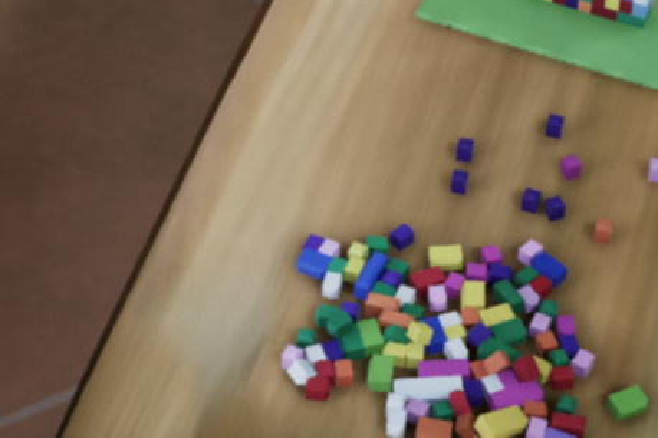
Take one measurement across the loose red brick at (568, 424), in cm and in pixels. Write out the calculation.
True size ~ 1.6 cm
Edges: (550, 421), (584, 427)
Size in pixels = sqrt((584 - 550)**2 + (427 - 421)**2) = 35 px
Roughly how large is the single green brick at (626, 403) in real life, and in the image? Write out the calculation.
True size ~ 1.8 cm
Edges: (609, 410), (645, 396)
Size in pixels = sqrt((645 - 609)**2 + (410 - 396)**2) = 39 px
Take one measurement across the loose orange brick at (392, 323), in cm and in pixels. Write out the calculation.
True size ~ 1.6 cm
Edges: (377, 319), (408, 327)
Size in pixels = sqrt((408 - 377)**2 + (327 - 319)**2) = 32 px
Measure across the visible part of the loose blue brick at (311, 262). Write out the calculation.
True size ~ 1.6 cm
Edges: (298, 258), (327, 268)
Size in pixels = sqrt((327 - 298)**2 + (268 - 258)**2) = 31 px
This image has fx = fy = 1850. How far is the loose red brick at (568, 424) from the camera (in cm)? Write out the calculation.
Depth = focal length * true size / size in pixels = 1850 * 1.6 / 35 = 84.6 cm
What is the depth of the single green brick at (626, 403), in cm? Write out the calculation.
Depth = focal length * true size / size in pixels = 1850 * 1.8 / 39 = 85.4 cm
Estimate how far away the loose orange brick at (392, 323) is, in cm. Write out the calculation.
Depth = focal length * true size / size in pixels = 1850 * 1.6 / 32 = 92.5 cm
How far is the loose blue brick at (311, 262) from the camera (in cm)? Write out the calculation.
Depth = focal length * true size / size in pixels = 1850 * 1.6 / 31 = 95.5 cm
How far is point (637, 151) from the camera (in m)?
1.004
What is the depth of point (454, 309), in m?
0.926
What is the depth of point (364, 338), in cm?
90.1
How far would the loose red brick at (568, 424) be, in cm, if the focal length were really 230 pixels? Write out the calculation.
Depth = focal length * true size / size in pixels = 230 * 1.6 / 35 = 10.5 cm
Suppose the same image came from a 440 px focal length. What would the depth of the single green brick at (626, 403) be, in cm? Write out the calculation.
Depth = focal length * true size / size in pixels = 440 * 1.8 / 39 = 20.3 cm
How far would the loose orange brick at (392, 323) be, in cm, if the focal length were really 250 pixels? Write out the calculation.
Depth = focal length * true size / size in pixels = 250 * 1.6 / 32 = 12.5 cm
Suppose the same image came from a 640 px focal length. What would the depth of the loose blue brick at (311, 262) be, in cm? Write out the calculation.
Depth = focal length * true size / size in pixels = 640 * 1.6 / 31 = 33.0 cm
